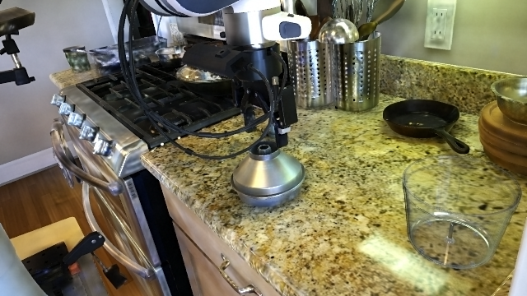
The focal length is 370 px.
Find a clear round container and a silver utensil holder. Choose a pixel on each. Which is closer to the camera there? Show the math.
Clear round container: pixel (460, 196), depth ≈ 54.4 cm
Silver utensil holder: pixel (373, 54), depth ≈ 88.3 cm
Depths: 54.4 < 88.3
Answer: clear round container
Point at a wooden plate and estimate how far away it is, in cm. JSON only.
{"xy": [510, 146], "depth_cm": 62.9}
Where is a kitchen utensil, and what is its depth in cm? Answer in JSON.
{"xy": [362, 30], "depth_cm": 84.5}
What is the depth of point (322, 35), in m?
0.80
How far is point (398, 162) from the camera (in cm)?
72.2
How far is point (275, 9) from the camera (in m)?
0.53
